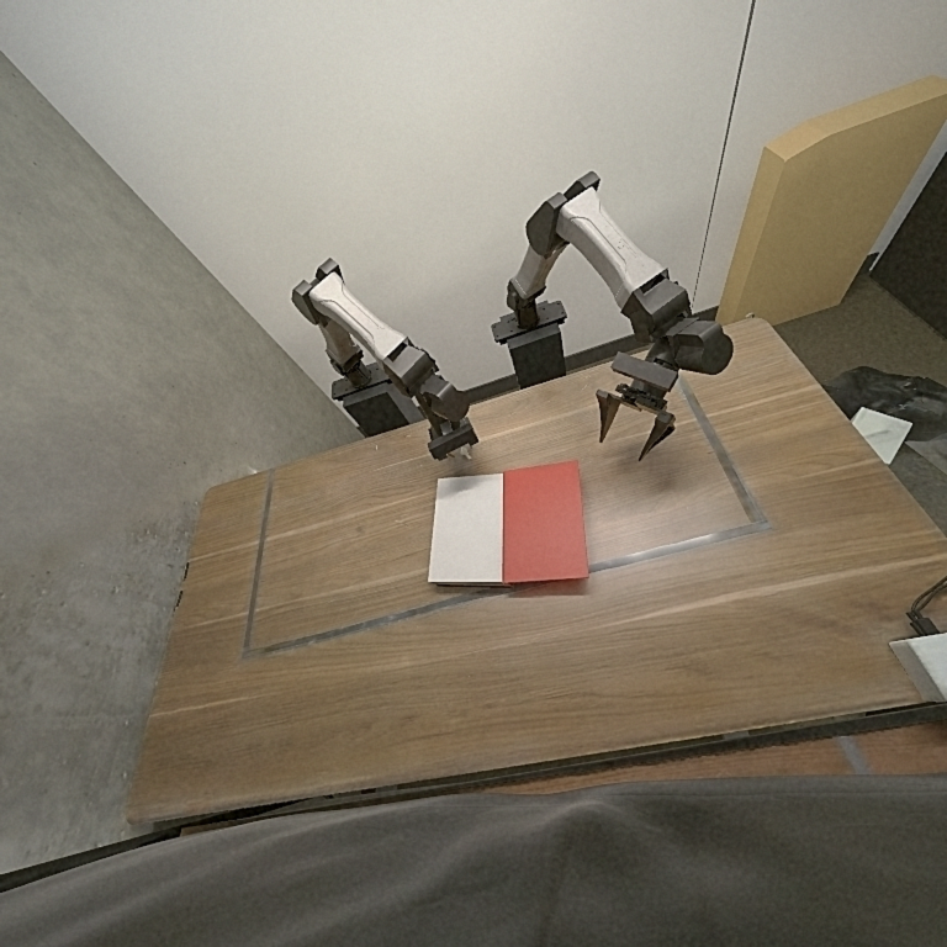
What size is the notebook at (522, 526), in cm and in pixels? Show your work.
Physical size ~ 29.9 cm
Edges: (431, 539), (583, 518)
Apparent size = sqrt((583 - 431)**2 + (539 - 518)**2) = 153 px
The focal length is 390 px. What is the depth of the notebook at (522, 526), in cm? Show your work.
Distance from the camera = focal length * physical size / apparent size = 390 * 29.9 / 153 = 76.2 cm
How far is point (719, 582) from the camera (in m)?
0.648
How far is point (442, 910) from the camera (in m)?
0.295
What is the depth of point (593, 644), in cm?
65.7
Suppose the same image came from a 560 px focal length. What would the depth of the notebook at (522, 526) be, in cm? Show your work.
Distance from the camera = focal length * physical size / apparent size = 560 * 29.9 / 153 = 109.4 cm
